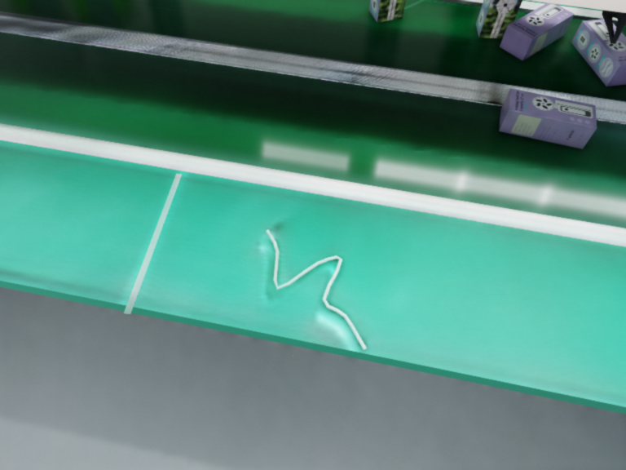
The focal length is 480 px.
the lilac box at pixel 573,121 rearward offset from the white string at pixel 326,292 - 20.1 cm
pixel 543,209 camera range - 101.5 cm
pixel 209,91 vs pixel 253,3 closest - pixel 209,91
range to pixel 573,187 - 105.2 cm
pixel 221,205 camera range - 98.6 cm
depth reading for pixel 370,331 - 84.0 cm
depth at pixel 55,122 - 111.9 cm
